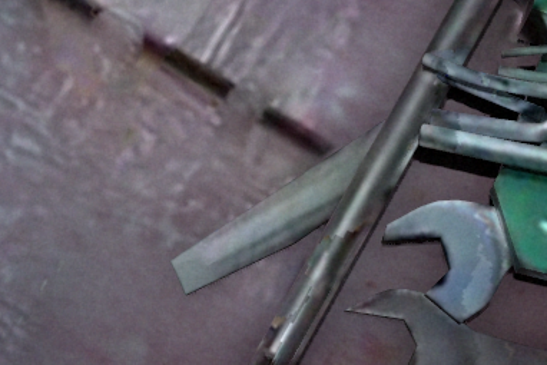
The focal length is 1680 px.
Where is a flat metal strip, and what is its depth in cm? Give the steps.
Pixel: (272, 218)
Edge pixels: (275, 191), (304, 236)
Size in the image = √((304 - 275)² + (236 - 191)²) = 54 px
Physical size ≈ 1.3 cm
Distance = focal length · physical size / size in the image = 1680 · 1.3 / 54 = 40.4 cm
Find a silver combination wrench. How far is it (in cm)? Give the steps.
Pixel: (453, 221)
Edge pixels: (422, 206), (493, 294)
Size in the image = √((493 - 422)² + (294 - 206)²) = 113 px
Physical size ≈ 2.7 cm
Distance = focal length · physical size / size in the image = 1680 · 2.7 / 113 = 40.1 cm
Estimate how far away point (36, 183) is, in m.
0.416
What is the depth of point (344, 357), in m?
0.410
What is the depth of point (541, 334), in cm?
41.2
